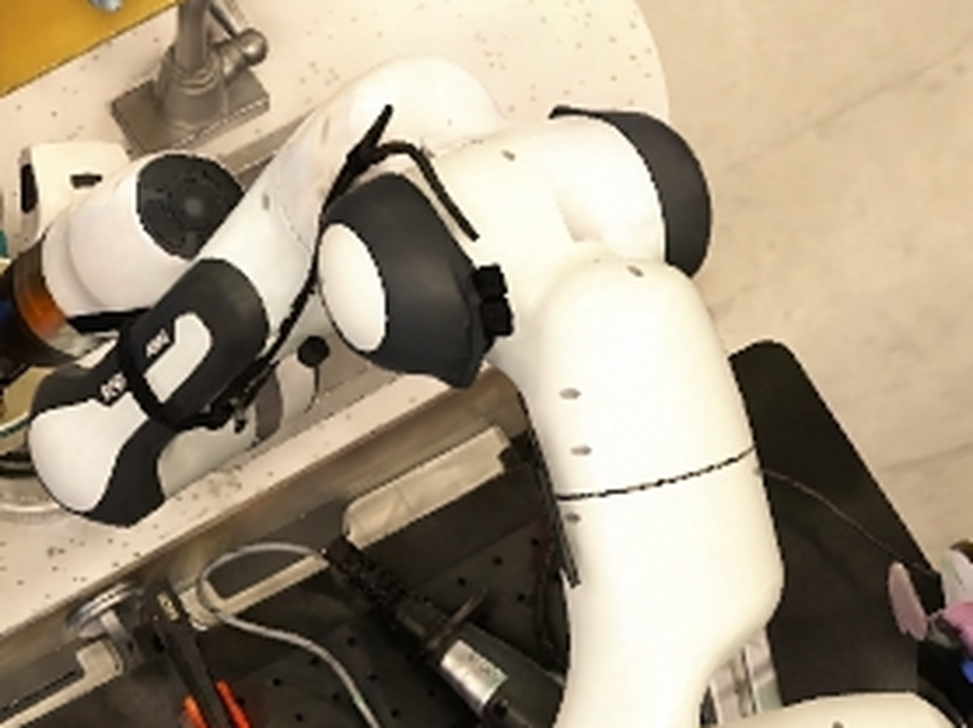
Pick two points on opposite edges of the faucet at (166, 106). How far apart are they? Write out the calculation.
Physical size ≈ 8.5 cm
Edge pixels: (122, 132), (234, 69)
Size in pixels = sqrt((234 - 122)^2 + (132 - 69)^2) = 129 px
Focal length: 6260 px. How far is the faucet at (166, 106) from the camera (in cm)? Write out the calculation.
Depth = focal length * physical size / size in pixels = 6260 * 8.5 / 129 = 412.5 cm
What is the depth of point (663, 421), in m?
3.168
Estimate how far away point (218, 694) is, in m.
3.657
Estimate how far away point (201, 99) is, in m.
3.982
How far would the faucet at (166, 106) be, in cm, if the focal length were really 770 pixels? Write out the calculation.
Depth = focal length * physical size / size in pixels = 770 * 8.5 / 129 = 50.7 cm
